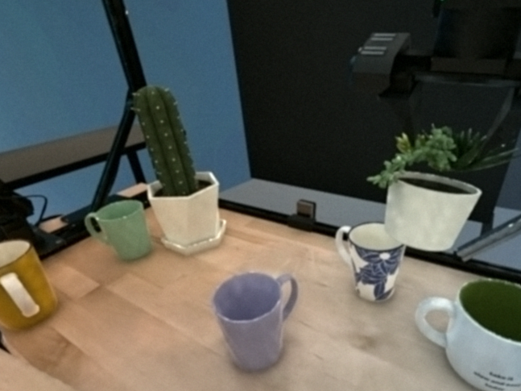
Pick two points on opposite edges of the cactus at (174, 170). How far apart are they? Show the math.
Real size ≈ 29.1 cm
Opposite edges: (139, 89), (205, 240)
Apparent size = √((205 − 139)² + (240 − 89)²) = 165 px
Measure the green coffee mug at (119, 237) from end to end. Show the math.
Real size ≈ 12.0 cm
Opposite edges: (111, 204), (126, 261)
Apparent size = √((126 − 111)² + (261 − 204)²) = 59 px
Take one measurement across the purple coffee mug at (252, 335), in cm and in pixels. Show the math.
Real size ≈ 12.3 cm
Opposite edges: (251, 370), (255, 272)
Apparent size = √((255 − 251)² + (370 − 272)²) = 98 px
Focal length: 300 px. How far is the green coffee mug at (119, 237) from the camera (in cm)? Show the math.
Depth = focal length × real size ÷ apparent size = 300 × 12.0 ÷ 59 = 61.0 cm
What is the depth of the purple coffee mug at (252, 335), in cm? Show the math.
Depth = focal length × real size ÷ apparent size = 300 × 12.3 ÷ 98 = 37.7 cm
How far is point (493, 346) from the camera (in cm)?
30.0
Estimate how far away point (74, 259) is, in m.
0.629
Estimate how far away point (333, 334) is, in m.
0.425
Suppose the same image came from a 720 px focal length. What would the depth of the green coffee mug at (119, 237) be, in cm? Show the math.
Depth = focal length × real size ÷ apparent size = 720 × 12.0 ÷ 59 = 146.4 cm
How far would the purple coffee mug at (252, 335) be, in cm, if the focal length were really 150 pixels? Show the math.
Depth = focal length × real size ÷ apparent size = 150 × 12.3 ÷ 98 = 18.8 cm
